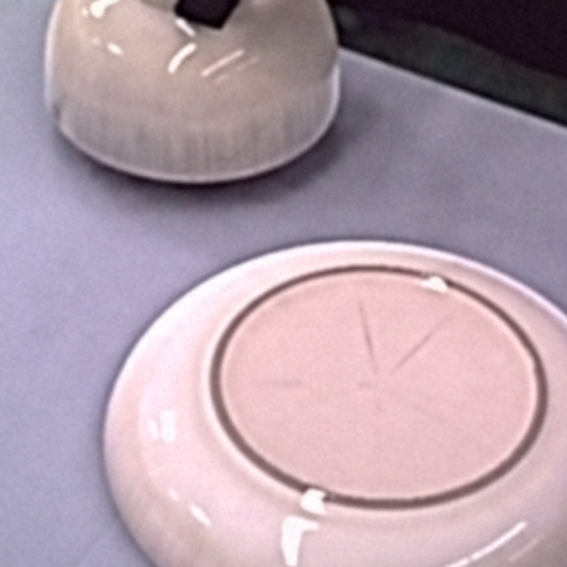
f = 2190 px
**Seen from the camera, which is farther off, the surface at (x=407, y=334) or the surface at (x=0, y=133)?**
surface at (x=0, y=133)

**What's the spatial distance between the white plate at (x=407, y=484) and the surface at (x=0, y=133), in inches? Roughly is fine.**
10

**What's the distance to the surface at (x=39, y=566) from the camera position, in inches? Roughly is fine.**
27

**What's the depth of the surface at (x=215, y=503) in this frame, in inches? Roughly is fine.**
27

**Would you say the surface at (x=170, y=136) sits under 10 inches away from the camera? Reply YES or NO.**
NO

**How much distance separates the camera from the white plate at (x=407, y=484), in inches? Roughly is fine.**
27

